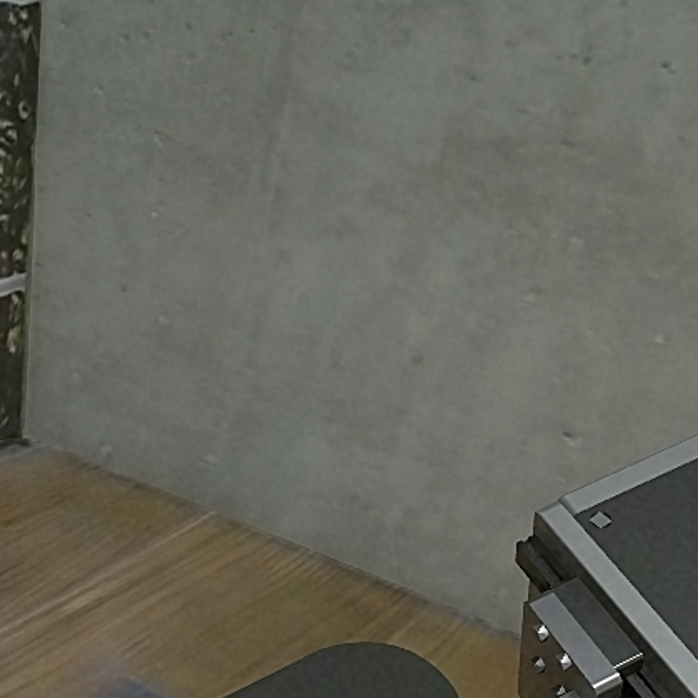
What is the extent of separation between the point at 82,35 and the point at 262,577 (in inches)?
15.73

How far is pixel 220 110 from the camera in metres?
0.86

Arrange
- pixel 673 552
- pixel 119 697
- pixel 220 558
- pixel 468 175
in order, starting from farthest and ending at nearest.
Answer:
pixel 220 558, pixel 468 175, pixel 119 697, pixel 673 552

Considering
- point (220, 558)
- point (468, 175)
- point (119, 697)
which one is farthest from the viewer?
point (220, 558)

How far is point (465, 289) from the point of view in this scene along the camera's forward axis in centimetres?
80.2

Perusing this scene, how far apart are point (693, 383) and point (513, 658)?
203mm

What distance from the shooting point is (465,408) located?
32.10 inches

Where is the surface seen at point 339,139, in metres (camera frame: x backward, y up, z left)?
(-0.822, 0.134, 0.007)

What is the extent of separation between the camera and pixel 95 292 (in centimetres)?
92.6

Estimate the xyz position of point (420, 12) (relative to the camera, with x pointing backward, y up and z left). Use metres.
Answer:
(-0.785, 0.204, -0.043)

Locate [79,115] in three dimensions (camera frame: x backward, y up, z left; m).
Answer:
(-0.906, 0.167, 0.194)

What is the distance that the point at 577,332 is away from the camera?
0.78m

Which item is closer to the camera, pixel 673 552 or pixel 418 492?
pixel 673 552

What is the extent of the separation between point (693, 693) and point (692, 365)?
52.7cm

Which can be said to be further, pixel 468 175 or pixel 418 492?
pixel 418 492

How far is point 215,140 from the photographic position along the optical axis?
861 millimetres

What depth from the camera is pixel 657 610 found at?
0.26 metres

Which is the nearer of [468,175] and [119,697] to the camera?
[119,697]

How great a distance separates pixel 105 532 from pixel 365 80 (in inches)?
13.48

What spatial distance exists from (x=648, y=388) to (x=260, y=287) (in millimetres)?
267

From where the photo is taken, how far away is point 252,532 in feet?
2.91

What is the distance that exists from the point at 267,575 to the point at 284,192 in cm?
25.5

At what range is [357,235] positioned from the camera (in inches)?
32.59
